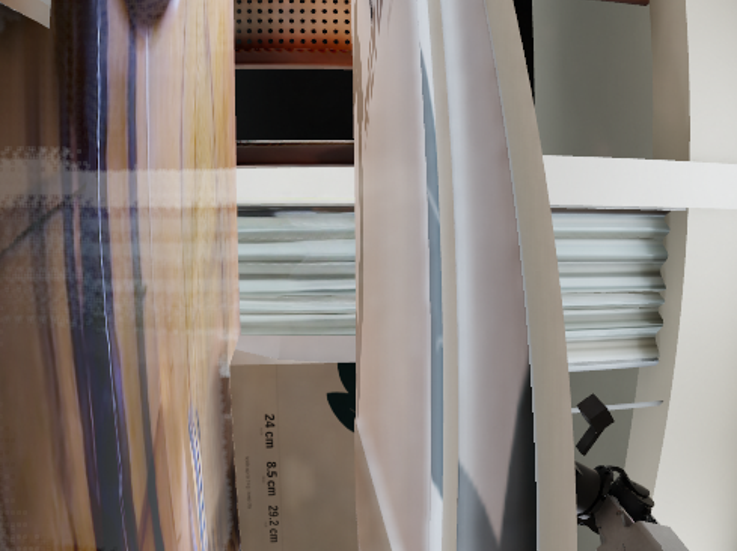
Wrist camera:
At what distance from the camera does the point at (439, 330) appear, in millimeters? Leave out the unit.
65
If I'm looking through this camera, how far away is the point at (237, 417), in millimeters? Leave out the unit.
582
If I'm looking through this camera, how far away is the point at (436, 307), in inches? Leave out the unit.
2.6
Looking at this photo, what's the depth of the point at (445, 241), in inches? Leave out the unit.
2.4
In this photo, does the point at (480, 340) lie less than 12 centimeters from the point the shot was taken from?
Yes
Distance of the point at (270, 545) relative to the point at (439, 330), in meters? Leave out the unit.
0.629
